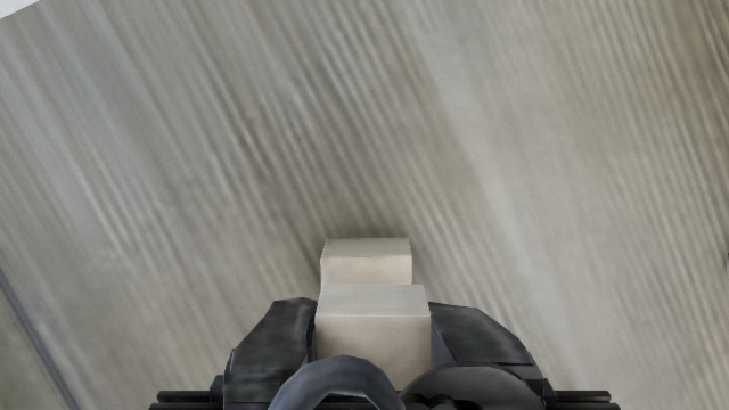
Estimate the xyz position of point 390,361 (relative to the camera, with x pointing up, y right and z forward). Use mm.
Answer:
(-39, 6, 178)

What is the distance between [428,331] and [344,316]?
0.070 ft

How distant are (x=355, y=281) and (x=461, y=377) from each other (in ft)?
0.328

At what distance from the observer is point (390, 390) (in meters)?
0.091

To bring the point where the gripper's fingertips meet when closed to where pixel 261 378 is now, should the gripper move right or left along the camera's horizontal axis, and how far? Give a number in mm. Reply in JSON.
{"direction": "left", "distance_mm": 23}

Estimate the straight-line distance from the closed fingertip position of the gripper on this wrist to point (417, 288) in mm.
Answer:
20

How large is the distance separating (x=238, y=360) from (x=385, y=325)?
4.1 centimetres

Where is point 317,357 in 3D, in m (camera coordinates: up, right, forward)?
(-0.038, -0.012, 0.178)

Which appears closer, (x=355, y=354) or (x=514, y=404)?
(x=514, y=404)

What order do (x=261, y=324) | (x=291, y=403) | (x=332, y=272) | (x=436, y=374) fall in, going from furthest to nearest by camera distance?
(x=332, y=272)
(x=261, y=324)
(x=436, y=374)
(x=291, y=403)

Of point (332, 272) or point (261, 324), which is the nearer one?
point (261, 324)

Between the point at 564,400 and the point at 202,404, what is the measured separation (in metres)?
0.079

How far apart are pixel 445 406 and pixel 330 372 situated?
56 mm

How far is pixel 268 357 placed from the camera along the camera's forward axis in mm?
152

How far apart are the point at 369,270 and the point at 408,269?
13 millimetres

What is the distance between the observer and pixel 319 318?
0.176m

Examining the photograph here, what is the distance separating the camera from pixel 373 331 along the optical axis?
177 millimetres

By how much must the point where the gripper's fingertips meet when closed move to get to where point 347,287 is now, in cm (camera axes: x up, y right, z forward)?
(1.5, -0.7, 0.3)

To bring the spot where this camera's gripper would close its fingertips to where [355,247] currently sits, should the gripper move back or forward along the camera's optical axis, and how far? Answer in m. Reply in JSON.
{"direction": "forward", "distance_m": 0.050}

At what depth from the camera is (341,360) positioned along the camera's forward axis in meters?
0.087

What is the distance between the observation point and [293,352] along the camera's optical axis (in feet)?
0.510

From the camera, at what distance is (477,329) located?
169 mm

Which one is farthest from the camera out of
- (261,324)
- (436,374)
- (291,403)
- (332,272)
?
(332,272)

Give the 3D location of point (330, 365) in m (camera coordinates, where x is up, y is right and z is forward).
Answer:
(-0.020, -0.004, 0.087)

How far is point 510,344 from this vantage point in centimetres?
16.1

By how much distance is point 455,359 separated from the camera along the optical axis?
5.96 inches

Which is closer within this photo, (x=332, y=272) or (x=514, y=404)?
(x=514, y=404)
